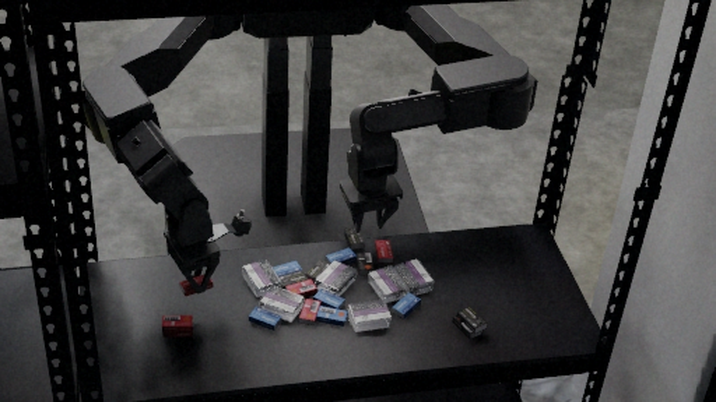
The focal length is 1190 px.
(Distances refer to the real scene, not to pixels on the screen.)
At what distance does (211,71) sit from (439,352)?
1899 millimetres

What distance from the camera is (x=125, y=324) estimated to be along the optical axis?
2.060 metres

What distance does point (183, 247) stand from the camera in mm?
1951

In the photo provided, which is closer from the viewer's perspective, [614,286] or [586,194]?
[614,286]

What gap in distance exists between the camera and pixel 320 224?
2.788 metres

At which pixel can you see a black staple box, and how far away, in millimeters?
(466, 314), 2087 millimeters

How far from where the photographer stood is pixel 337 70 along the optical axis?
3770 millimetres

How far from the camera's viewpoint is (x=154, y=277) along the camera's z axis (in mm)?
2158

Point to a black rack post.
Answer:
(62,225)

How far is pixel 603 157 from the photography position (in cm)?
348.3

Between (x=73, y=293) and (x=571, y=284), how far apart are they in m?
0.932

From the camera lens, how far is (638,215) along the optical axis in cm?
187.3

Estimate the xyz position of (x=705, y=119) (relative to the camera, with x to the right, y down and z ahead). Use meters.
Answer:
(0.598, -0.141, 2.048)

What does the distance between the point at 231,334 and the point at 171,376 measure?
0.449 feet

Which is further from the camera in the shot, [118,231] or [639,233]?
[118,231]

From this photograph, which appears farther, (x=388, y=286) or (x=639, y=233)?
(x=388, y=286)

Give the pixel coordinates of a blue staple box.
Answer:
[399,307]

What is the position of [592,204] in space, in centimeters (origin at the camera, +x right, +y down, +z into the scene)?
(65.0, 1.0, 330.4)

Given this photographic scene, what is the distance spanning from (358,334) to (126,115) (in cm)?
54.7

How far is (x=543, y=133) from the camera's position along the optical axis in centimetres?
356.0
